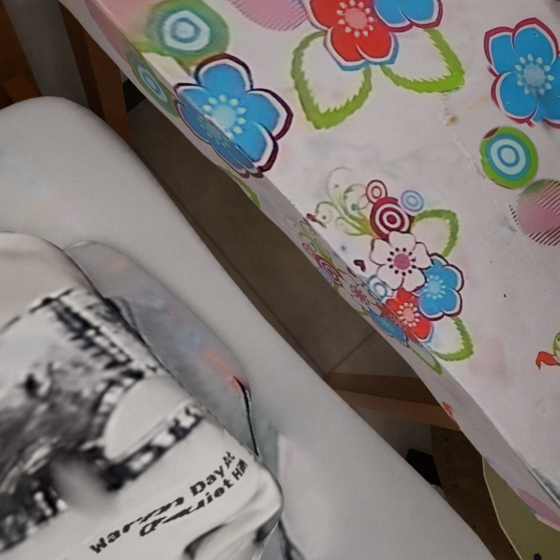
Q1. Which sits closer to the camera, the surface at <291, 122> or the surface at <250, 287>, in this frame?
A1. surface at <291, 122>

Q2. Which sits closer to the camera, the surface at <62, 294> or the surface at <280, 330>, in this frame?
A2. surface at <62, 294>

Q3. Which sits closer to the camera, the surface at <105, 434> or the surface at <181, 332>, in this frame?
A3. surface at <105, 434>

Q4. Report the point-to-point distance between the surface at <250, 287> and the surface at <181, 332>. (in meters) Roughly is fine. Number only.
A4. 0.62

